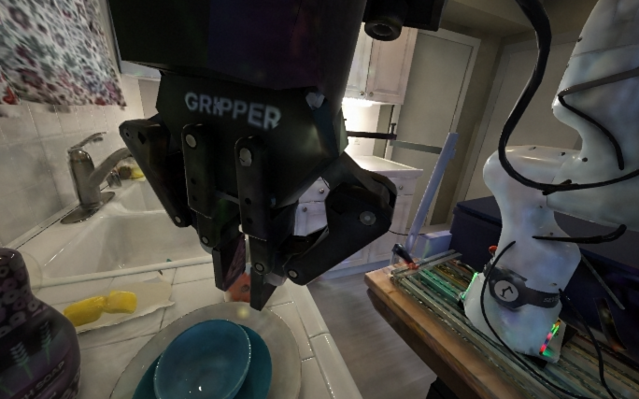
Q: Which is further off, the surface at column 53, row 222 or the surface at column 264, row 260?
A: The surface at column 53, row 222 is the more distant one.
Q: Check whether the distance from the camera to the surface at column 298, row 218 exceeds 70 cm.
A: yes
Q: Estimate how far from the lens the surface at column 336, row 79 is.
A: About 7 cm.
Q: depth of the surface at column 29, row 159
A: 56 cm or so.
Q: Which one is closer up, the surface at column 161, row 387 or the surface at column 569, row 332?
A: The surface at column 161, row 387.
